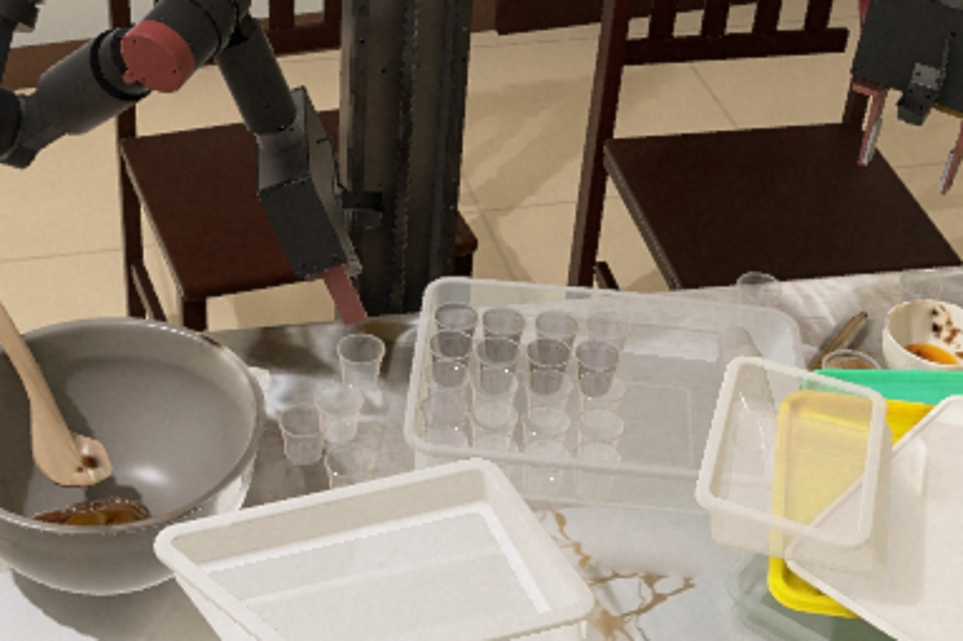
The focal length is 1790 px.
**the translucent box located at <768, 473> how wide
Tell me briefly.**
roughly 0.15m

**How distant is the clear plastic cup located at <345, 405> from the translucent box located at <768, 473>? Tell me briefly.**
About 0.40m, straight-line.

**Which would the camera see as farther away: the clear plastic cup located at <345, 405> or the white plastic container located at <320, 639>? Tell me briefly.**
My answer is the clear plastic cup.

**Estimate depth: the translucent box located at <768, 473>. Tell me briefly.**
Estimated at 1.44m.

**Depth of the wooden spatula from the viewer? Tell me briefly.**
Around 1.46m.

